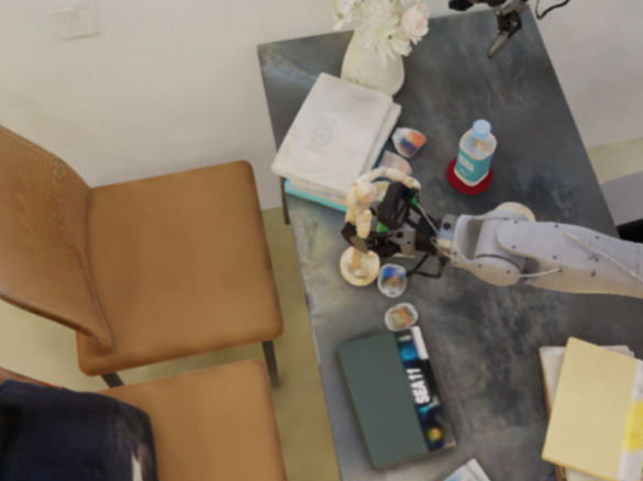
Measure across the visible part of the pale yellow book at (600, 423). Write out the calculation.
Real span ≈ 20.8 cm
Edges: (589, 474), (616, 352)
Apparent span = √((616 - 589)² + (474 - 352)²) = 125 px
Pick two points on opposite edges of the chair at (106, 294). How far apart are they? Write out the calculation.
Real span ≈ 45.3 cm
Edges: (92, 376), (127, 181)
Apparent span = √((127 - 92)² + (376 - 181)²) = 198 px
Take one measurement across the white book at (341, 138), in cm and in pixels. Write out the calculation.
Real span ≈ 16.1 cm
Edges: (294, 118), (372, 152)
Apparent span = √((372 - 294)² + (152 - 118)²) = 85 px
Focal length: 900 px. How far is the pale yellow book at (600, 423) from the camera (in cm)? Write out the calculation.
Distance = focal length × real span / apparent span = 900 × 20.8 / 125 = 149.8 cm
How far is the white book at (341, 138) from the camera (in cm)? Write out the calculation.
Distance = focal length × real span / apparent span = 900 × 16.1 / 85 = 170.5 cm
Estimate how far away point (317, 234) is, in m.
1.681
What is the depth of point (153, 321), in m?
1.916
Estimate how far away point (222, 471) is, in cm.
176.4
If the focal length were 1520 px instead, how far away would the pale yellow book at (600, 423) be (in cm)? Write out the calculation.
Distance = focal length × real span / apparent span = 1520 × 20.8 / 125 = 252.9 cm
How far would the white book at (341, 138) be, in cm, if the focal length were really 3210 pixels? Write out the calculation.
Distance = focal length × real span / apparent span = 3210 × 16.1 / 85 = 608.0 cm
